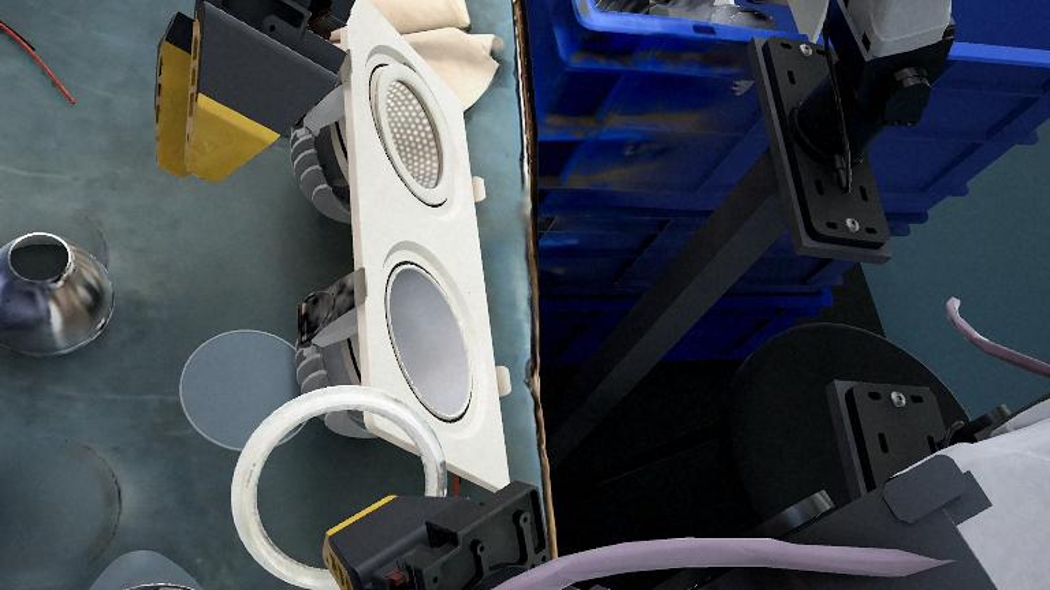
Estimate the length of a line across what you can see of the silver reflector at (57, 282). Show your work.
Real size ≈ 7.0 cm
Edge pixels: (57, 236), (57, 354)
Size in pixels = 354 - 236 = 118 px
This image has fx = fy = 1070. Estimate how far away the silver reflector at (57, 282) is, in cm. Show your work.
Depth = focal length · real size / size in pixels = 1070 · 7.0 / 118 = 63.5 cm
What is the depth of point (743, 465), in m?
1.130
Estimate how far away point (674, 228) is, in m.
1.286
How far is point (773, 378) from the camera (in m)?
1.190
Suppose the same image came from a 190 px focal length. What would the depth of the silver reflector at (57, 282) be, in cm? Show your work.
Depth = focal length · real size / size in pixels = 190 · 7.0 / 118 = 11.3 cm
